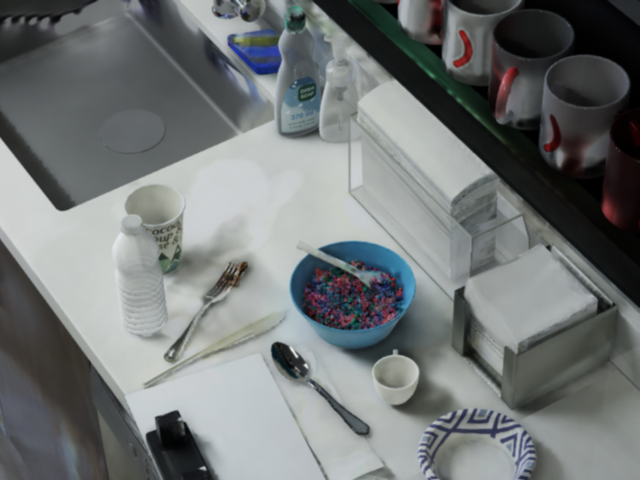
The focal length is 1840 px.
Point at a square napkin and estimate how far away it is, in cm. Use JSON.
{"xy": [522, 297], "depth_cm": 243.3}
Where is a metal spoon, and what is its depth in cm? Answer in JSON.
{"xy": [281, 354], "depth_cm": 254.0}
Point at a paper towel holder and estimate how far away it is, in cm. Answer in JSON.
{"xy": [425, 222], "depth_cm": 258.3}
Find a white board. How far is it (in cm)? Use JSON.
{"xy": [241, 397], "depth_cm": 250.6}
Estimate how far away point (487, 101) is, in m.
1.914
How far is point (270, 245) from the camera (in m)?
2.709
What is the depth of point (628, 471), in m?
2.384
